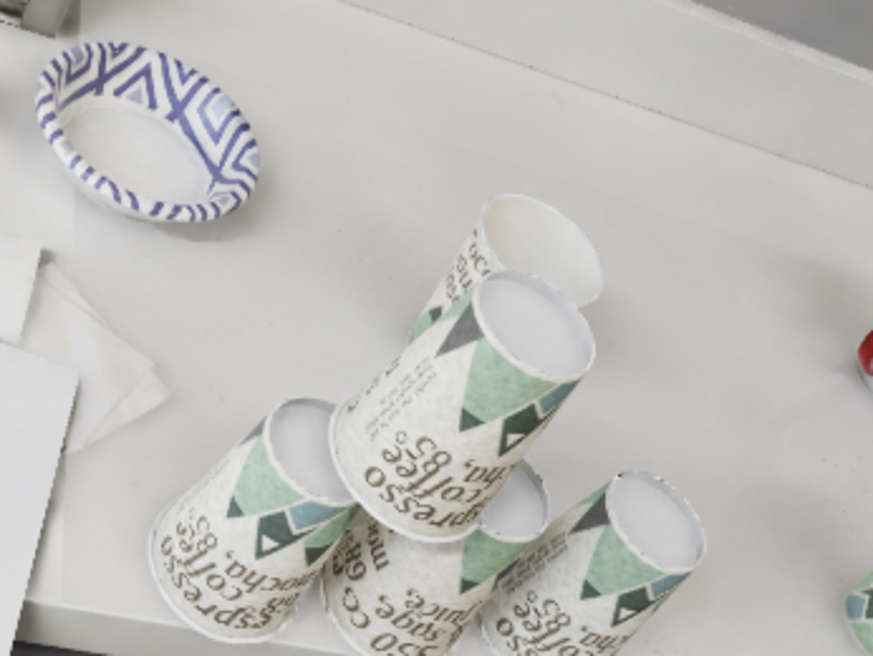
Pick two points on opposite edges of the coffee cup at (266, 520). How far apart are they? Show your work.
Actual size ≈ 7.4 cm
Edge pixels: (215, 464), (316, 575)
Apparent size = sqrt((316 - 215)^2 + (575 - 464)^2) = 150 px
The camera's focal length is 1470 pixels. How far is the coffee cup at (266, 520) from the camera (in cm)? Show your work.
Depth = focal length * actual size / apparent size = 1470 * 7.4 / 150 = 72.5 cm
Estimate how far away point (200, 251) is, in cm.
92.1
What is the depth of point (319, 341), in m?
0.916
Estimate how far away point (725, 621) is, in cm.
91.7
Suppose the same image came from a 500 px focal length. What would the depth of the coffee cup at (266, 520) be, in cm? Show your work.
Depth = focal length * actual size / apparent size = 500 * 7.4 / 150 = 24.7 cm
